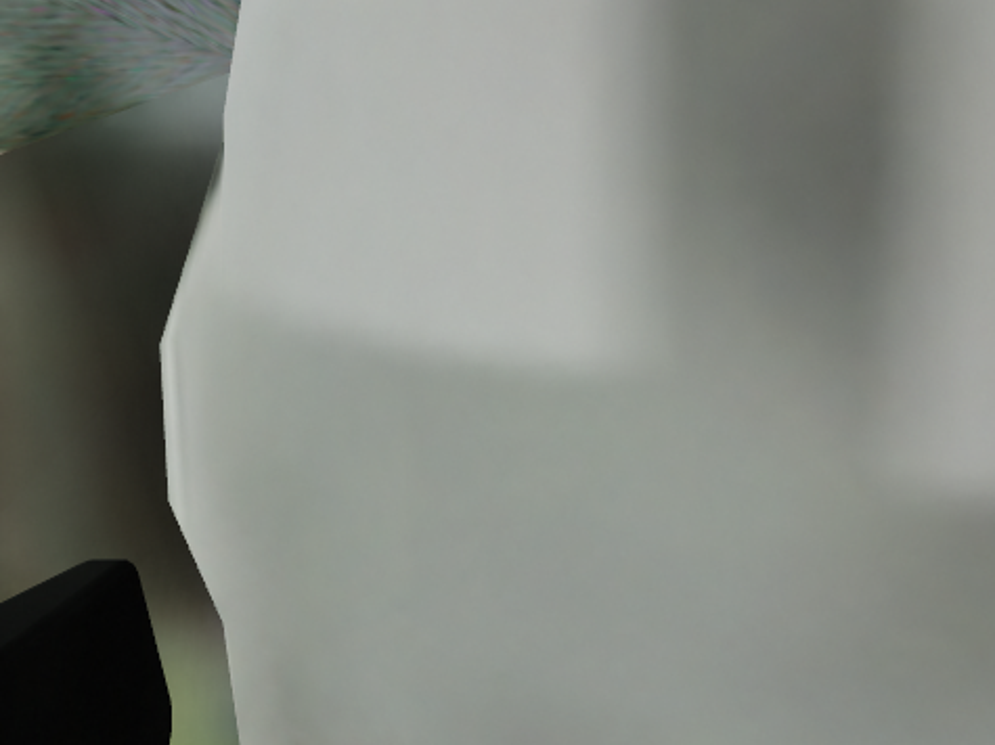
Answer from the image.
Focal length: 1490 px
### If you want to line up with the surface at <5, 344>, is it a left or a right move?
Left, that's it.

### How far must the fingertips go to be at the surface at <34, 520>?
The surface at <34, 520> is 7.6 centimeters away.

### Looking down the gripper's axis, how far ahead of the tips is the surface at <40, 128>?
Close to 4.8 centimeters.

### How far does the hand need to go straight ahead to be even with the surface at <5, 344>?
4.1 centimeters in the pointing direction.

